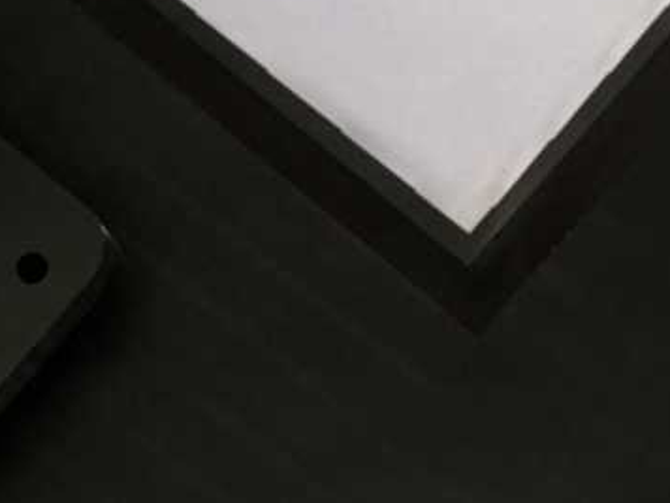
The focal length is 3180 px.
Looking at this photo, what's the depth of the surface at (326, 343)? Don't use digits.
Five hundred ninety-four millimetres.
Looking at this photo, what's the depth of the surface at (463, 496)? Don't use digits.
Five hundred eighty-two millimetres.
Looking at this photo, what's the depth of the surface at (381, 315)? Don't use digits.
Five hundred ninety-four millimetres.
